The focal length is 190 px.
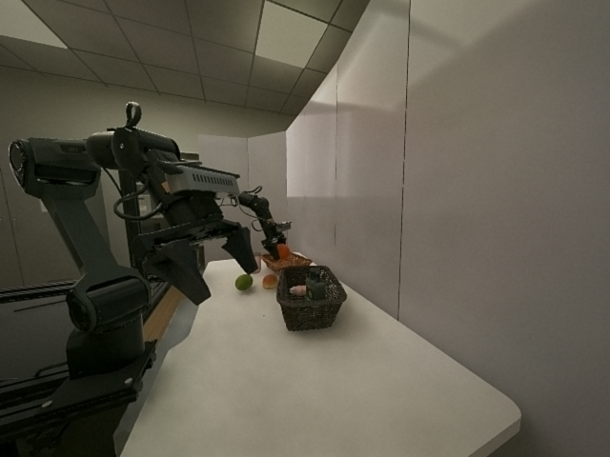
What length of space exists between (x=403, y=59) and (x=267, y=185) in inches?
54.40

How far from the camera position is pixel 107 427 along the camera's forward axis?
0.63 m

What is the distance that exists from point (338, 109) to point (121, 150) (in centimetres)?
83.1

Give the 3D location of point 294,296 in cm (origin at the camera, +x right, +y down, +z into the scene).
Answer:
(-3.6, 24.8, 69.3)

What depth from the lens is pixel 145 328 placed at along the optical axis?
5.734 ft

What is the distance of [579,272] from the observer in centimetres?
26.1

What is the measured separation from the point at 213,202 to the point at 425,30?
58.8 centimetres

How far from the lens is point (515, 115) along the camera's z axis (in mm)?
305

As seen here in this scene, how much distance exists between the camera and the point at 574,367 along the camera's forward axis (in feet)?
0.89

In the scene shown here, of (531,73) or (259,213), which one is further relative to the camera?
(259,213)

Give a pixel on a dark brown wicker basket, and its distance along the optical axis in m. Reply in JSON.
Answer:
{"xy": [302, 318], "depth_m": 0.504}

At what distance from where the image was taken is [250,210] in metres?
1.83

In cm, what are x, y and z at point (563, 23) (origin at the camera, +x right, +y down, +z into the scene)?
(34.8, -27.7, 25.6)

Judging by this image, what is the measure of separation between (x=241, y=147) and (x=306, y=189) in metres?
0.92

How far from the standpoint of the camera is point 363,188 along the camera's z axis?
68.7 cm

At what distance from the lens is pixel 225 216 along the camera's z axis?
1.77 metres

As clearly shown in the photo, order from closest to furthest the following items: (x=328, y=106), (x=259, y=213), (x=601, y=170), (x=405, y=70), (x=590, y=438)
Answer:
(x=601, y=170), (x=590, y=438), (x=405, y=70), (x=259, y=213), (x=328, y=106)

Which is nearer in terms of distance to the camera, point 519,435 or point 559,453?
point 559,453
